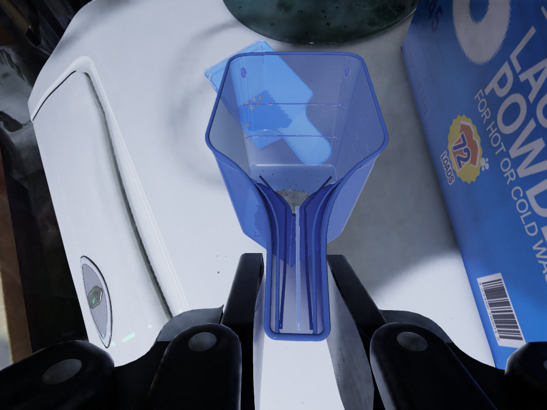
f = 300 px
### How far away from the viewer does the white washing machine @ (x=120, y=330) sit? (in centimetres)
27.2 cm.

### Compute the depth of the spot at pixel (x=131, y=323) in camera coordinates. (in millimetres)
264 mm.

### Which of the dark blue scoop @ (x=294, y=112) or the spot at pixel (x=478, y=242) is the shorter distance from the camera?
The dark blue scoop @ (x=294, y=112).

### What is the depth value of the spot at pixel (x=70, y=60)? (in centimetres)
36.7 cm.

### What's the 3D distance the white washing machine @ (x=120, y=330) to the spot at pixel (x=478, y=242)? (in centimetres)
29.8 cm.

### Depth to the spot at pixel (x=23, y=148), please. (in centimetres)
148.5 cm.

